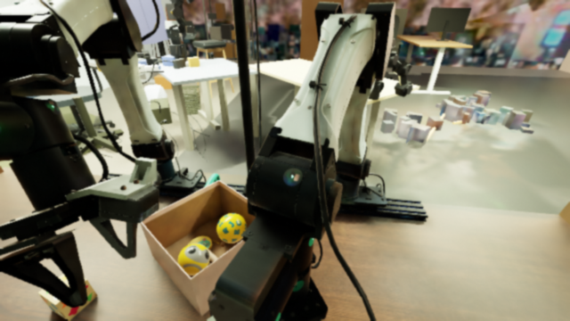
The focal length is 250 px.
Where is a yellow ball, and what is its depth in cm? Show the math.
Location: (226, 229)
Edge pixels: (225, 242), (236, 214)
Span in pixels = √((236 - 225)² + (242 - 214)²) = 30 px
Physical span ≈ 6.3 cm
Distance = focal length · physical span / span in pixels = 250 · 6.3 / 30 = 52.5 cm
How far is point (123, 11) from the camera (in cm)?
42.8
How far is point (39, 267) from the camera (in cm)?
24.9
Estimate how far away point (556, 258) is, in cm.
54.6
